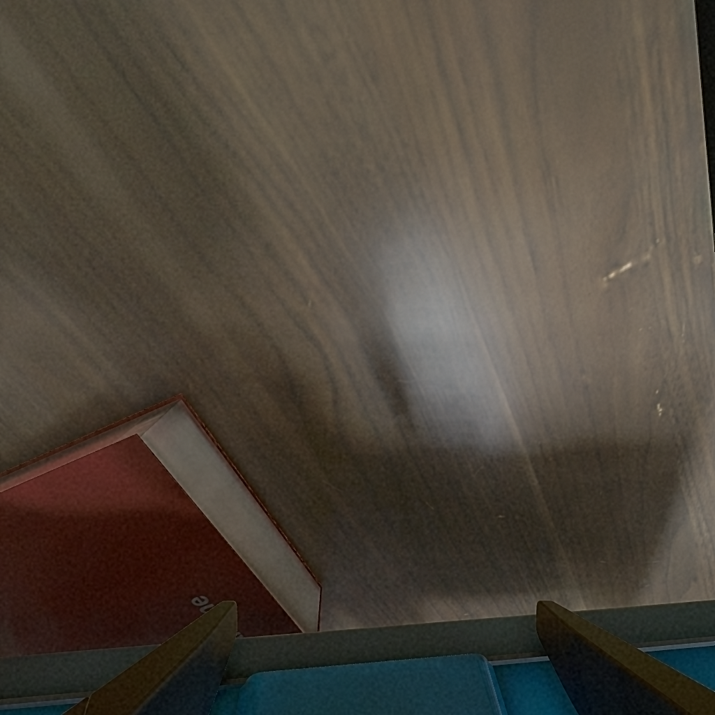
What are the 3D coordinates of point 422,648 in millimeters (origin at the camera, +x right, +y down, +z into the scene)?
(20, 92, 95)

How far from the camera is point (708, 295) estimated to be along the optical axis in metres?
0.143

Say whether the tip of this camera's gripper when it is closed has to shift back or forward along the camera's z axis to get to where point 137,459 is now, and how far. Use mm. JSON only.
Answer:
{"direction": "forward", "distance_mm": 32}

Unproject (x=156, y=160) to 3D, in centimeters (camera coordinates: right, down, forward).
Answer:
(-7.7, -7.5, 11.5)

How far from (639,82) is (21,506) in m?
0.296

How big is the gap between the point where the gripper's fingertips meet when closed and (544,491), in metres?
0.140

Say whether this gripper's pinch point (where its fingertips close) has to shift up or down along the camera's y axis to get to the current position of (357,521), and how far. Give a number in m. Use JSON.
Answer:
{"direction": "down", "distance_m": 0.026}

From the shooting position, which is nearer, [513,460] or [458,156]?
[458,156]

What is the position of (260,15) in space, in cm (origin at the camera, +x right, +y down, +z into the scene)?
(-3.3, -11.6, 10.2)

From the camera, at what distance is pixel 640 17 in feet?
0.350

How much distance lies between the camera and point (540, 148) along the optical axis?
11.9cm

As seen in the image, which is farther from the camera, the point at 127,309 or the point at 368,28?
the point at 127,309

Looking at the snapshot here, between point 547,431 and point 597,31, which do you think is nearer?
point 597,31

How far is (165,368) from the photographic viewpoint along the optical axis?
145mm

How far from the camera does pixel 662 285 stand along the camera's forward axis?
14.0cm

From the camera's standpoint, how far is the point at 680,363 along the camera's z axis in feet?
0.508

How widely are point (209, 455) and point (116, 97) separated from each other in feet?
0.488

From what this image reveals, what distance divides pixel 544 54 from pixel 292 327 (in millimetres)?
140

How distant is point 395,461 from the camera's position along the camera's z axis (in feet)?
0.554

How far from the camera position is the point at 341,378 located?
150 mm

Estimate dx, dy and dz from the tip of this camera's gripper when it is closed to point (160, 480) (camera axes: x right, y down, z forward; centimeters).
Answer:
(-8.9, -2.4, 3.6)

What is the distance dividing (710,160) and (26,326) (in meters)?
0.374

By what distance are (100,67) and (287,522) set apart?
0.720 ft

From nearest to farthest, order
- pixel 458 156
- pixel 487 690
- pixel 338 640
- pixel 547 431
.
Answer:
pixel 487 690 < pixel 338 640 < pixel 458 156 < pixel 547 431

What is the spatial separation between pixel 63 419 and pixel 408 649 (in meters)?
0.183

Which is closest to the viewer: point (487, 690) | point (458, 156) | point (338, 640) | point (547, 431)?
point (487, 690)

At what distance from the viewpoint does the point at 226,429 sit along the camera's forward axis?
157 millimetres
